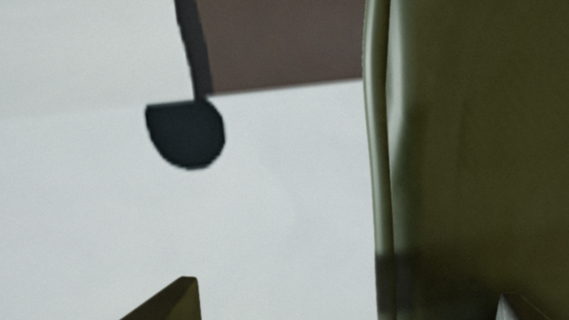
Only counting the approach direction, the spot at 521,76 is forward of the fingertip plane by 0.5 inches.
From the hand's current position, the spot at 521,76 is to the right.
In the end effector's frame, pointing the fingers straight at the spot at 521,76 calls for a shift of 1.0 inches to the right and 1.6 inches up.
